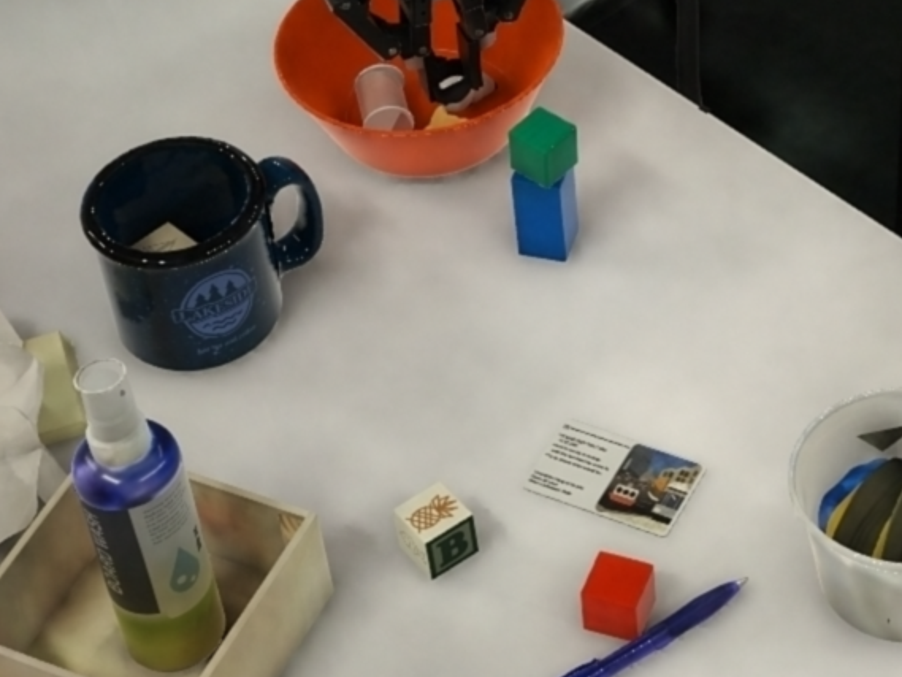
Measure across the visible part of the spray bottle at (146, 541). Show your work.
Physical span ~ 5.1 cm
Edge pixels: (97, 554), (201, 527)
Apparent span = sqrt((201 - 97)**2 + (554 - 527)**2) = 107 px
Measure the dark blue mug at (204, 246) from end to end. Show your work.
Physical span ~ 13.3 cm
Edge pixels: (103, 281), (322, 207)
Apparent span = sqrt((322 - 103)**2 + (281 - 207)**2) = 231 px
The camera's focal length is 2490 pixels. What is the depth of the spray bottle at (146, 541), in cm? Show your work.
Distance from the camera = focal length * physical span / apparent span = 2490 * 5.1 / 107 = 118.7 cm
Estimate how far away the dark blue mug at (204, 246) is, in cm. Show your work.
Distance from the camera = focal length * physical span / apparent span = 2490 * 13.3 / 231 = 143.4 cm
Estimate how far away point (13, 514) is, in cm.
130.9
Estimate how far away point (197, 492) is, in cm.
127.1
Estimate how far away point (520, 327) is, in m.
1.415
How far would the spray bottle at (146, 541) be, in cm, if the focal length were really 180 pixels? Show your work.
Distance from the camera = focal length * physical span / apparent span = 180 * 5.1 / 107 = 8.6 cm
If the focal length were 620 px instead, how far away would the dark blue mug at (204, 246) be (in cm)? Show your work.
Distance from the camera = focal length * physical span / apparent span = 620 * 13.3 / 231 = 35.7 cm
